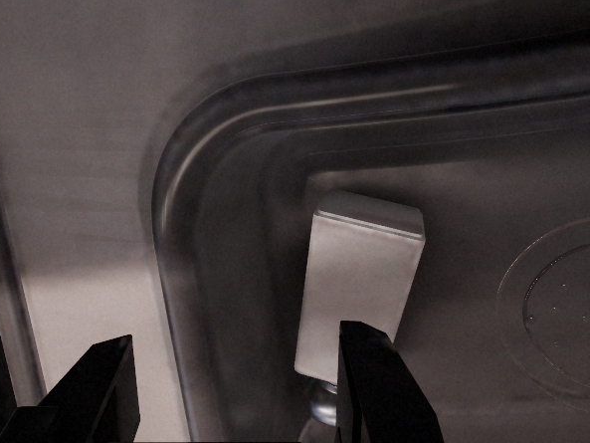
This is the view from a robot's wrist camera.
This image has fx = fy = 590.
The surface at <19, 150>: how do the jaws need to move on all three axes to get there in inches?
Move 2.8 inches to the left, 1.7 inches up and 2.4 inches forward.
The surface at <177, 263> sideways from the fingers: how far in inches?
It's 0.7 inches to the left.
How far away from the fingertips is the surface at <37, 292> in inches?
approx 3.4 inches
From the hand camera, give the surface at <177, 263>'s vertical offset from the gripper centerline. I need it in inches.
Target offset 0.7 inches up.
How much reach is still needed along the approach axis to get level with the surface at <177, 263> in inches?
Estimated 1.4 inches.
